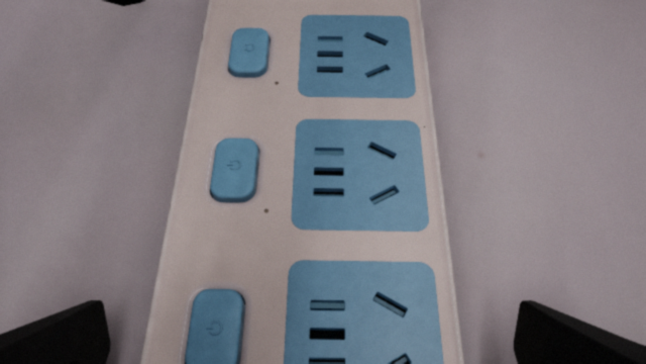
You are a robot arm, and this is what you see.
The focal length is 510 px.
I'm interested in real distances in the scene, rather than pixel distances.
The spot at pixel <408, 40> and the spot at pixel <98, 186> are 10.9 cm apart.
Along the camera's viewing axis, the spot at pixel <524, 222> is 15.7 cm out.
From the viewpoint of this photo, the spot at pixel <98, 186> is 16.3 cm away.
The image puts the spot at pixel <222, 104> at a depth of 14.3 cm.
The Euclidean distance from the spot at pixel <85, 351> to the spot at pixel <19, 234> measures 6.3 cm.
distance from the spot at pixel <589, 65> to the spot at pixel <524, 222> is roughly 7.6 cm
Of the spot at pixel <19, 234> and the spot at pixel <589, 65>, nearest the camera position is the spot at pixel <19, 234>.
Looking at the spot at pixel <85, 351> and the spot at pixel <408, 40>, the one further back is the spot at pixel <408, 40>.
